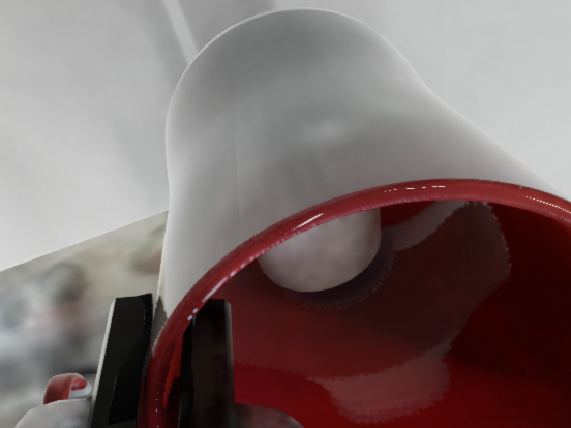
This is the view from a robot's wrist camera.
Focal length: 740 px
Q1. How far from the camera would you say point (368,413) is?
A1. The camera is 17.7 cm from point (368,413).

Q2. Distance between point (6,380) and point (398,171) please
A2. That's roughly 49.4 cm.

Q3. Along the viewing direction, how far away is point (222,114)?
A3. 16.1 cm.

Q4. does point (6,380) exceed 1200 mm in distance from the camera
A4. no

